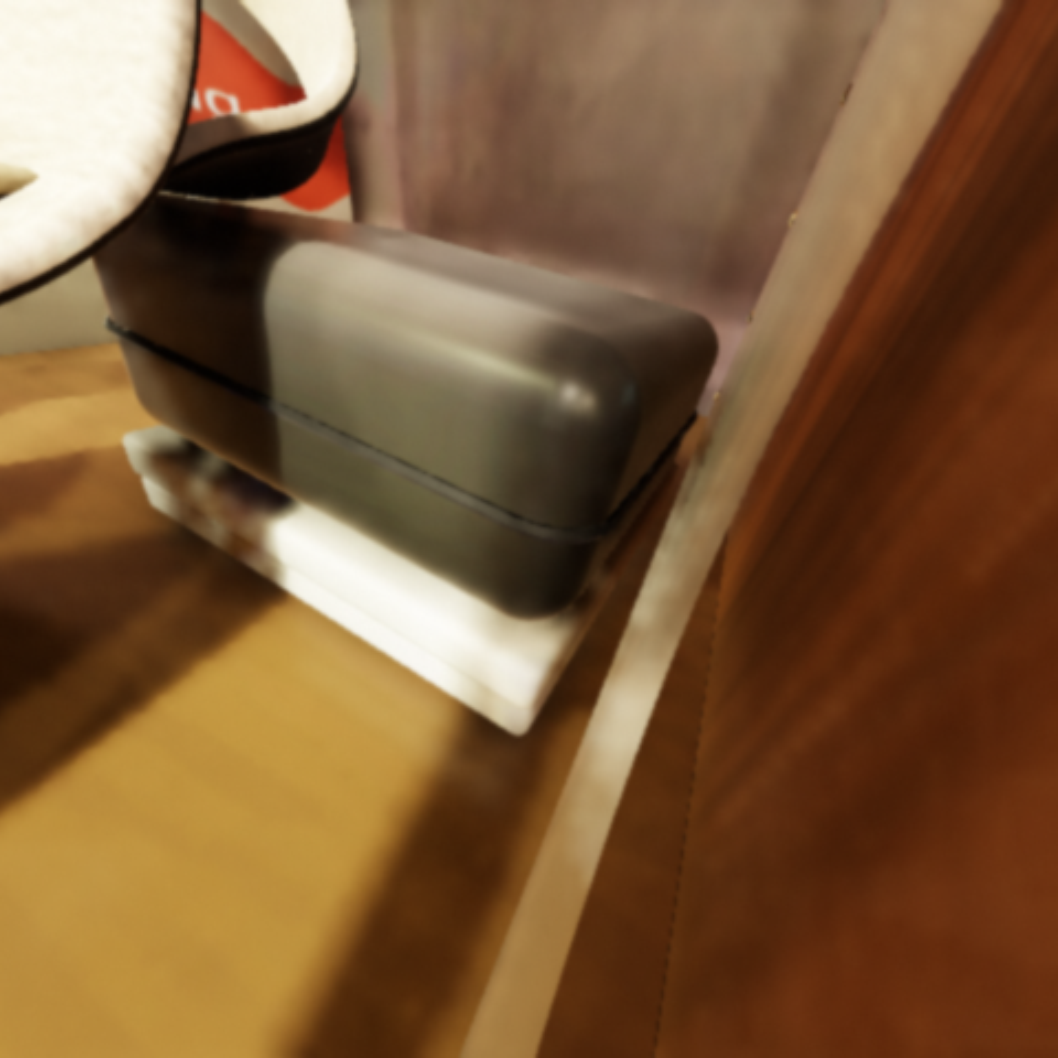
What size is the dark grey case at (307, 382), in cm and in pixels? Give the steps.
True span ≈ 9.8 cm
Edges: (103, 325), (660, 481)
Span in the image = √((660 − 103)² + (481 − 325)²) = 578 px
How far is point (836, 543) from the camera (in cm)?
5.6
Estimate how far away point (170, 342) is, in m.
0.072
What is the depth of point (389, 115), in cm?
23.9
